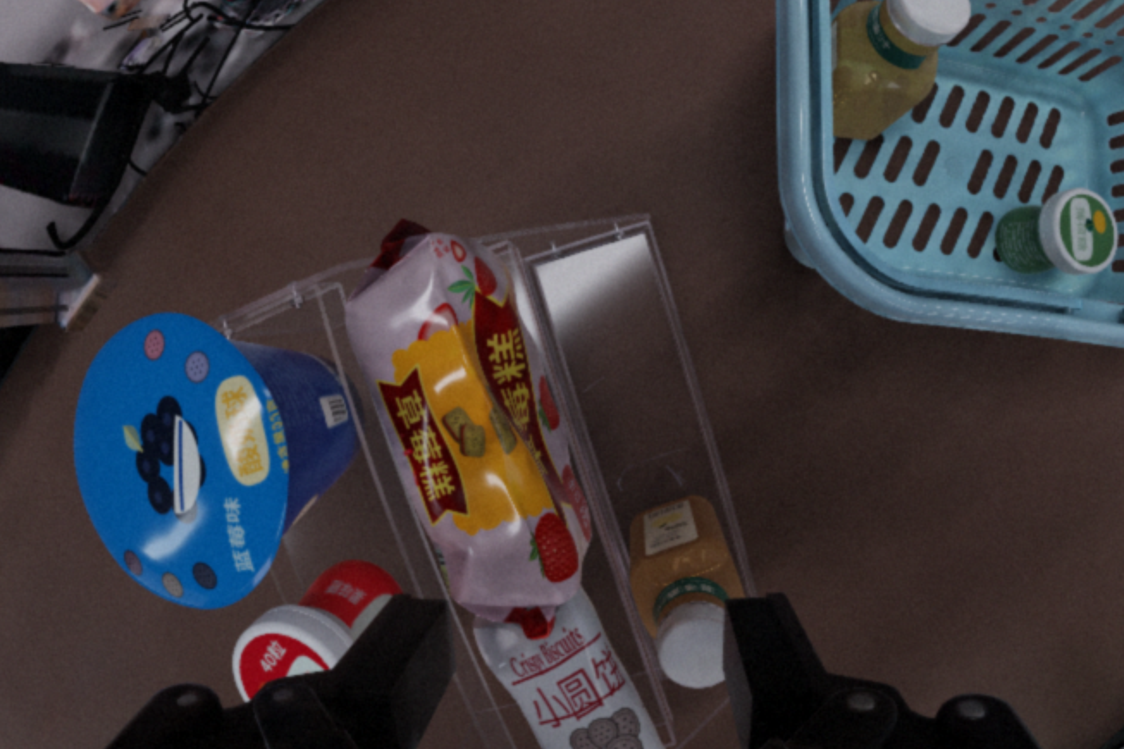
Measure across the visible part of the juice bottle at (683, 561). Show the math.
Real size ≈ 5.6 cm
Edges: (630, 581), (726, 545)
Size in the image = √((726 − 630)² + (581 − 545)²) = 103 px
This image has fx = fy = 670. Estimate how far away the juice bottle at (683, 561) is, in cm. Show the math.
Distance = focal length × real size ÷ size in the image = 670 × 5.6 ÷ 103 = 36.4 cm
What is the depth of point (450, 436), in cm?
26.3
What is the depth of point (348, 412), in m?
0.264
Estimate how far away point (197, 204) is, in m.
0.412
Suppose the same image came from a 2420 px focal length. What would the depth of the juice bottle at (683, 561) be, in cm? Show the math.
Distance = focal length × real size ÷ size in the image = 2420 × 5.6 ÷ 103 = 131.6 cm
